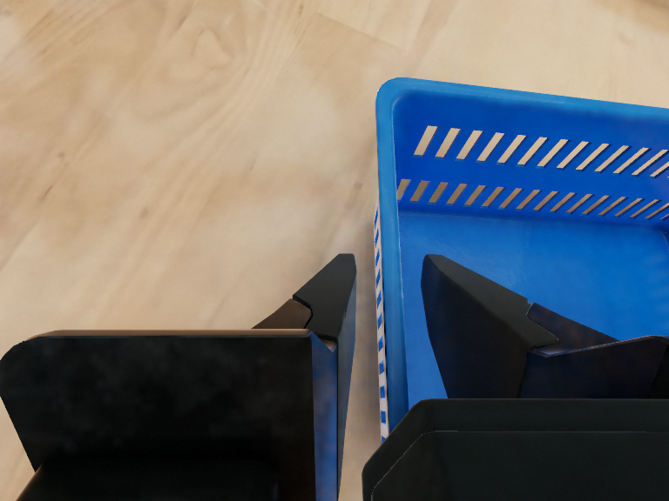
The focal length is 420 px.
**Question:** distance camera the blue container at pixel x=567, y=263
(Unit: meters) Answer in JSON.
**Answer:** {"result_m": 0.166}

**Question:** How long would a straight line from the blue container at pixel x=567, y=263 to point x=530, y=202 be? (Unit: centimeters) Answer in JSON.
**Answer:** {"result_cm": 2.9}

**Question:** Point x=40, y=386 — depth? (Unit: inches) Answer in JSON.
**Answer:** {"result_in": 1.5}

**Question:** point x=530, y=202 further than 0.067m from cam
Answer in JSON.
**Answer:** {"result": true}

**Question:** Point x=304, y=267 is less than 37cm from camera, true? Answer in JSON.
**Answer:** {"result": true}

